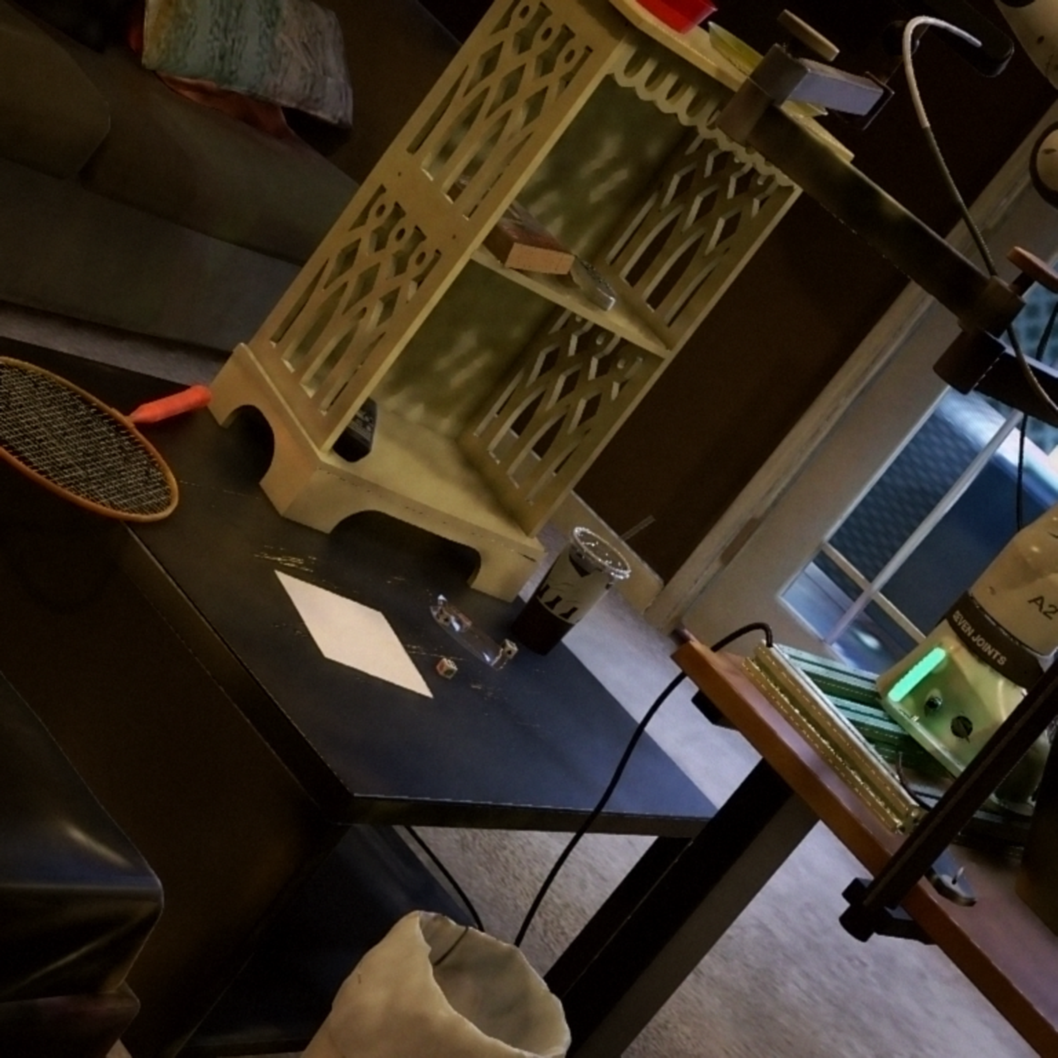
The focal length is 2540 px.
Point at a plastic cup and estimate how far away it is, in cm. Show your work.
Location: (586, 579)
Edges: (527, 647), (592, 562)
Span in the image = √((592 - 527)² + (647 - 562)²) = 107 px
Physical span ≈ 14.5 cm
Depth = focal length · physical span / span in the image = 2540 · 14.5 / 107 = 344.2 cm
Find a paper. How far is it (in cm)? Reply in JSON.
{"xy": [356, 641], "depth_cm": 290.8}
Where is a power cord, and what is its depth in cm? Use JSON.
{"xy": [663, 696], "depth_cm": 265.0}
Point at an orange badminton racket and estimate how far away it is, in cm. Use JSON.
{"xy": [167, 407], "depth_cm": 307.4}
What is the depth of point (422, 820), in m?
2.69
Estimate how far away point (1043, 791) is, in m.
2.54
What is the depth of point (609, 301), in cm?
318.3
